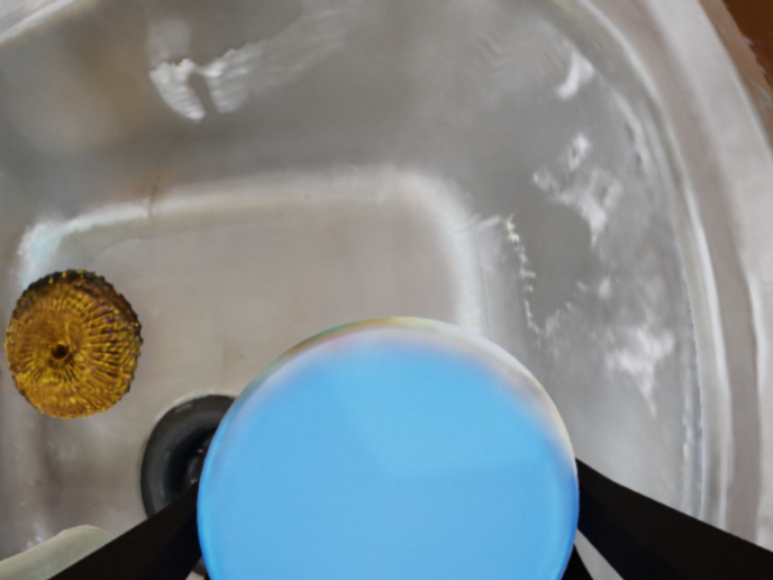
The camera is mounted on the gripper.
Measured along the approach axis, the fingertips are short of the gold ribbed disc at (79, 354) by 10 cm.
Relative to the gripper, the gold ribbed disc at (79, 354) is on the left.
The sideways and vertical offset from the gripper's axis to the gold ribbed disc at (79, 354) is 17 cm left and 3 cm down.
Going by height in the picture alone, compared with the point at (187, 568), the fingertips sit higher.
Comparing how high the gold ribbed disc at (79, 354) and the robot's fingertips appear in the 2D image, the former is higher.
